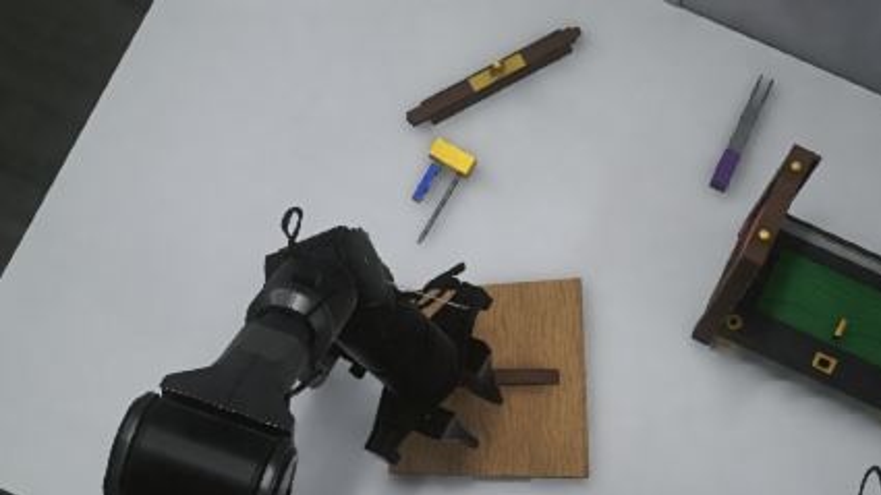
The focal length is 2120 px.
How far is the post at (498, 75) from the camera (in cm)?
175.4
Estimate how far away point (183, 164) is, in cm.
171.5
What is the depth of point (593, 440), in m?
1.669
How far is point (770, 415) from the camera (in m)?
1.678
